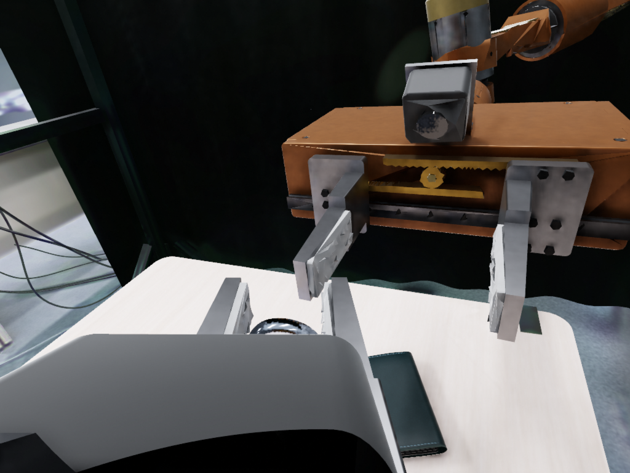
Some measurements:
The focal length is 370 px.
[request] From where the camera sits, does the spot at pixel 528,169 lie nearer than the spot at pixel 210,319? Yes or no?
[reply] no
[request] From where the camera sits, does the spot at pixel 559,193 lie nearer than the spot at pixel 499,266? Yes or no?
[reply] no
[request] From where the camera sits, does the spot at pixel 341,250 lie nearer than the spot at pixel 374,394? Yes or no?
[reply] no
[request] Tell me the distance from the camera to the spot at pixel 319,156. In inches, please. Use a full sentence.
[reply] As far as I can tell, the spot at pixel 319,156 is 6.9 in from the camera.
[request] Determine the distance from the spot at pixel 528,169 to the spot at pixel 499,266. In inches, please. Use a full sentence.
[reply] The spot at pixel 528,169 and the spot at pixel 499,266 sit about 2.2 in from each other.
